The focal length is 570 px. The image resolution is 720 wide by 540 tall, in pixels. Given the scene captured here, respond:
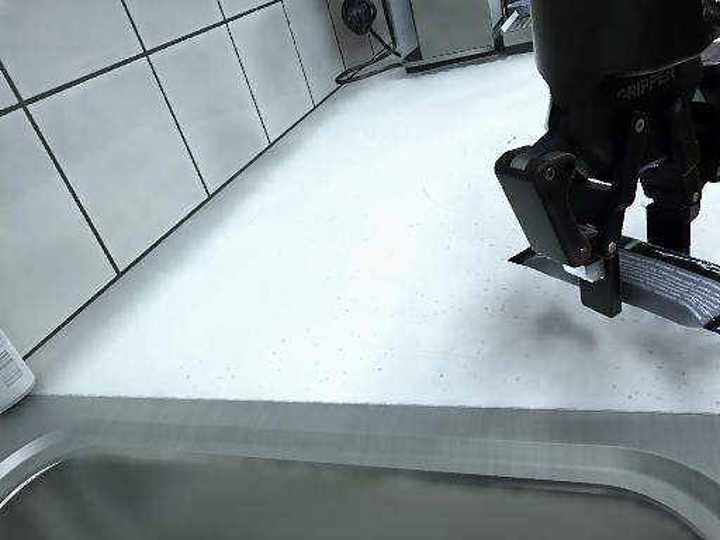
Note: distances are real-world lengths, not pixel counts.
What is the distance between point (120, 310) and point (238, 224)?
0.179 m

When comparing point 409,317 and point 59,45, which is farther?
point 59,45

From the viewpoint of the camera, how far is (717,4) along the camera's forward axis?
0.168 meters

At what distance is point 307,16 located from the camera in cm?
112.5

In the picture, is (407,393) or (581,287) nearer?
(581,287)

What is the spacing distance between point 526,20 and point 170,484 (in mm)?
1016

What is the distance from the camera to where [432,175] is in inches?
26.13

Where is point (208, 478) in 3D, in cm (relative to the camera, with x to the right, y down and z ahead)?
(-9.8, 13.5, 37.2)

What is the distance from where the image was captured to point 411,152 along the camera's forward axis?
2.466 ft

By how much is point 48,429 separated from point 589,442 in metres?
0.374

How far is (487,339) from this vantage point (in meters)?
0.384

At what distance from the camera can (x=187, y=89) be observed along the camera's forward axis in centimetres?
78.6

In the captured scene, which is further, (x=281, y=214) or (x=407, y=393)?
(x=281, y=214)

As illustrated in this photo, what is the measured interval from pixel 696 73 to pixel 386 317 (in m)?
0.255

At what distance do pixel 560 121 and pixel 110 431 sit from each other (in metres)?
0.360

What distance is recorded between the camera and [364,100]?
42.51 inches

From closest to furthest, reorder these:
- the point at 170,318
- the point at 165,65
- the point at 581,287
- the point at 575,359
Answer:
the point at 581,287
the point at 575,359
the point at 170,318
the point at 165,65

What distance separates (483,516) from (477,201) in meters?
0.335

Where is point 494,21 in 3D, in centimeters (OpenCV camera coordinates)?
(25.4, -47.0, 108.9)

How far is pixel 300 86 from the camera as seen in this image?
108.0 cm

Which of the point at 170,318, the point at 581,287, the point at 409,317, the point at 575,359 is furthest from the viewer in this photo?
the point at 170,318

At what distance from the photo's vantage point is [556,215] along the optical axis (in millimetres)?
249

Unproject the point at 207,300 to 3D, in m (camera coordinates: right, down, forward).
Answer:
(-0.145, 0.029, 0.547)
